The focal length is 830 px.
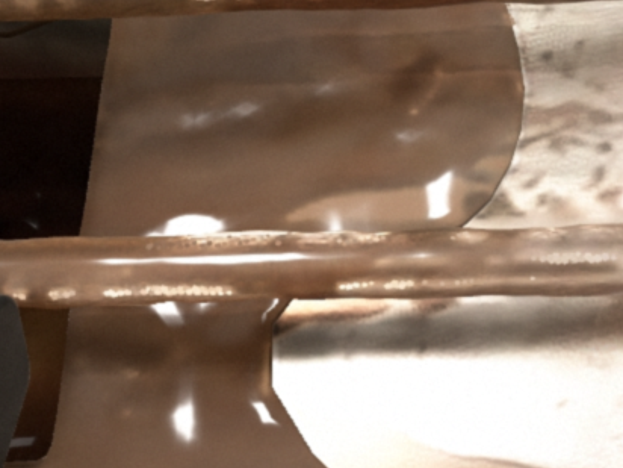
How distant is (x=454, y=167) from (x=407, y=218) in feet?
0.066

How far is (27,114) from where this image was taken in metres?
0.387

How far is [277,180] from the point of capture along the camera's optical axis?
0.238 meters

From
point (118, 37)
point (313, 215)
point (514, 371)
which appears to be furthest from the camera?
point (118, 37)

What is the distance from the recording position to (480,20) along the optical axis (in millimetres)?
250

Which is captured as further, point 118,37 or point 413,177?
point 118,37

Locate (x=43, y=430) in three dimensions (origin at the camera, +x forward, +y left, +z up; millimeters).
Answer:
(333, 104, -76)

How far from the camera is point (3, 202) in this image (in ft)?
1.206

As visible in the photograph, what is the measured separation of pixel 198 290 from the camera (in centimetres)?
18.9

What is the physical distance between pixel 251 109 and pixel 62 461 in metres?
0.109

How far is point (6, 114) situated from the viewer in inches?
15.25

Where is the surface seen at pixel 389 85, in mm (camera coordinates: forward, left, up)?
(245, -23, 44)

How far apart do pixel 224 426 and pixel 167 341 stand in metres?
0.028

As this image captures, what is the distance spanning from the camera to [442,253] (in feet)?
0.608

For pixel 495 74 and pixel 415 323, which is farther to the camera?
pixel 495 74

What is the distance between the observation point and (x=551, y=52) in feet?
0.804

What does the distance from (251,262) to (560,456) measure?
88 mm

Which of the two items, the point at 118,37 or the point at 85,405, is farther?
the point at 118,37

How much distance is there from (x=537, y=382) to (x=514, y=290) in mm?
34

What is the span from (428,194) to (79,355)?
0.339ft

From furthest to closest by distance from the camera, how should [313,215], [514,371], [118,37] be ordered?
[118,37] > [313,215] > [514,371]

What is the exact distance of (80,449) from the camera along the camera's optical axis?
215mm

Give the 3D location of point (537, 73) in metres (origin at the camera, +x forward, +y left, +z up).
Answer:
(0.243, -0.068, 0.048)
